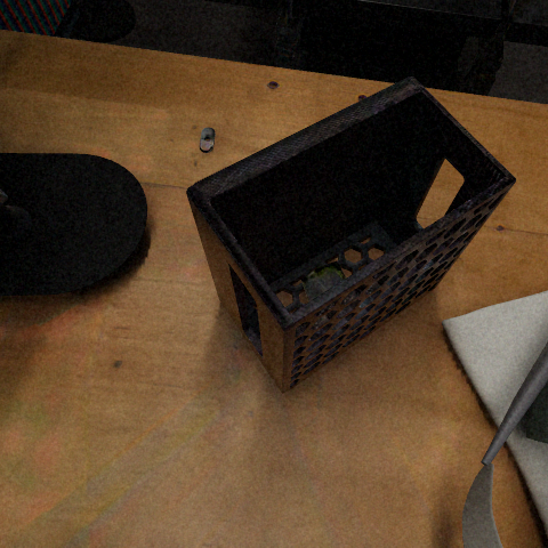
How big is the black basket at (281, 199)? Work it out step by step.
Physical span ≈ 16.3 cm
Opposite edges: (220, 301), (467, 130)
Span in pixels = √((467 − 220)² + (301 − 130)²) = 300 px
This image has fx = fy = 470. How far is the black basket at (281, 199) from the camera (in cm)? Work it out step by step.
Depth = focal length × physical span ÷ span in pixels = 470 × 16.3 ÷ 300 = 25.5 cm
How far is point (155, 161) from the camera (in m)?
0.373
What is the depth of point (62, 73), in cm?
40.3
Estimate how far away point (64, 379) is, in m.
0.298
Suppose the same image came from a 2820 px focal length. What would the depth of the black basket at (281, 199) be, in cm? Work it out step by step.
Depth = focal length × physical span ÷ span in pixels = 2820 × 16.3 ÷ 300 = 153.2 cm
